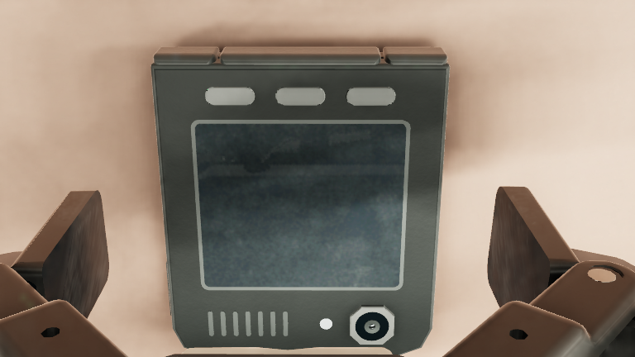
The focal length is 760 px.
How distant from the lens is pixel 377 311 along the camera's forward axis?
8.07 inches

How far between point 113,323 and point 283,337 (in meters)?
0.054

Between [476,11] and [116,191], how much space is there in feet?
0.354

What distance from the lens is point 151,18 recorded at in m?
0.193

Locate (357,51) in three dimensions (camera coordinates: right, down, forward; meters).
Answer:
(0.010, -0.031, 0.186)

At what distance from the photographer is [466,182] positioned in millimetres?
210

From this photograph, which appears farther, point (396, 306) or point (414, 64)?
point (396, 306)

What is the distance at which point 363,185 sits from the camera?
19.2 centimetres

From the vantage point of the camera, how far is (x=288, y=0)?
191mm

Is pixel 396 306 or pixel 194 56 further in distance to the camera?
pixel 396 306

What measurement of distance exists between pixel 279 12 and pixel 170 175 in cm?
5.0

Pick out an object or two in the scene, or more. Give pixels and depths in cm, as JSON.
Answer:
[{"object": "small black gadget", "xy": [341, 160], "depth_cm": 19.0}]

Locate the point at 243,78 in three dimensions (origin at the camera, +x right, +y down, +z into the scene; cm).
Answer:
(-1.8, -2.4, 18.2)

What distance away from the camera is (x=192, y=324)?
208 mm

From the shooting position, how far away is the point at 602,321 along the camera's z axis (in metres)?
0.109

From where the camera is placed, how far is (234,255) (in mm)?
200

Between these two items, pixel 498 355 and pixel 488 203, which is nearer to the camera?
pixel 498 355

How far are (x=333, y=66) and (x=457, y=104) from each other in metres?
0.039
